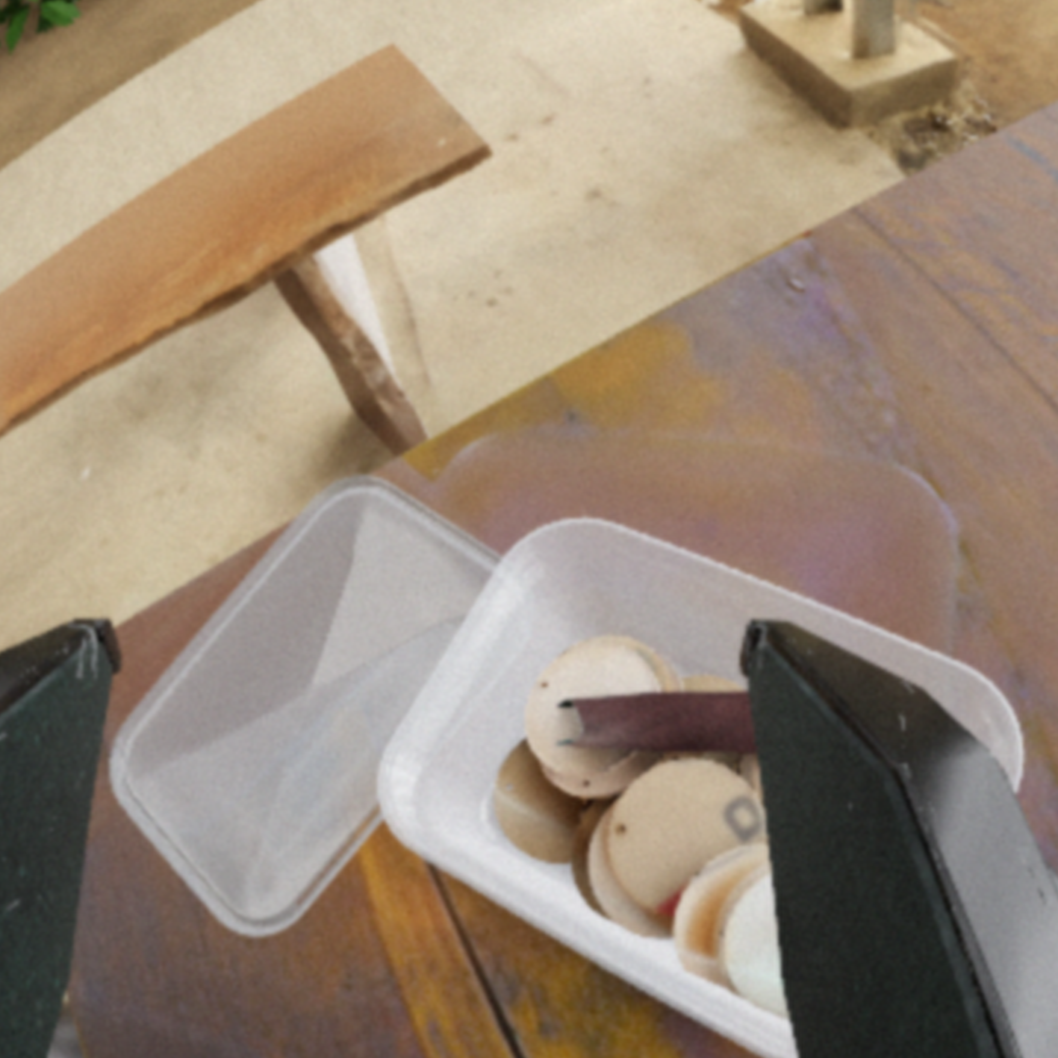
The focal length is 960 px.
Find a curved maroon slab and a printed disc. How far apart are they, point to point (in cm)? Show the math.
Curved maroon slab: at (664, 726), depth ~ 28.9 cm
Printed disc: at (658, 826), depth ~ 27.8 cm
Offset in the image plane ~ 2.9 cm
Depth offset = 28.9 - 27.8 = 1.1 cm
Straight-line distance = sqrt(offset in the image plane**2 + depth offset**2) = sqrt(2.9**2 + 1.1**2) = 3.1 cm
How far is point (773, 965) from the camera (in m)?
0.247
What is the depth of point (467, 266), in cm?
152.3
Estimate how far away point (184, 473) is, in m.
1.516
